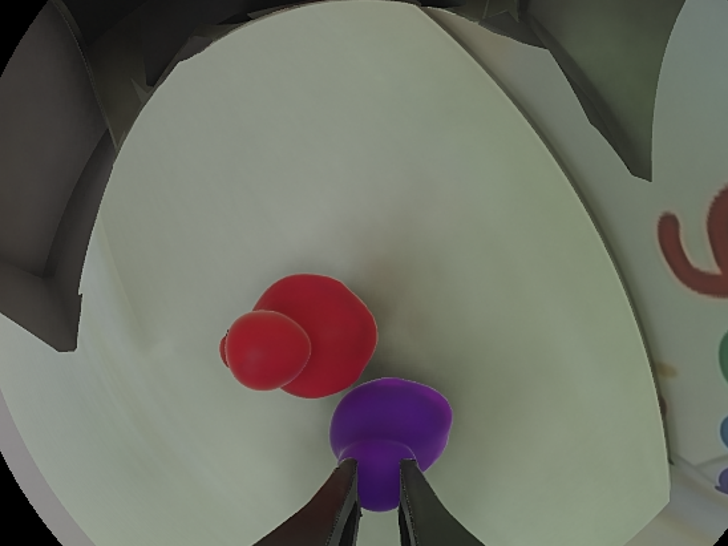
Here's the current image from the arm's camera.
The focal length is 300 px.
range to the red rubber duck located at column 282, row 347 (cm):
7.9
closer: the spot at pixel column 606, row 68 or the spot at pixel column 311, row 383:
spot at pixel column 606, row 68
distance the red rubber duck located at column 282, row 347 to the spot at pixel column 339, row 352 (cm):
2.5
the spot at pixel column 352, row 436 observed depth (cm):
9.9
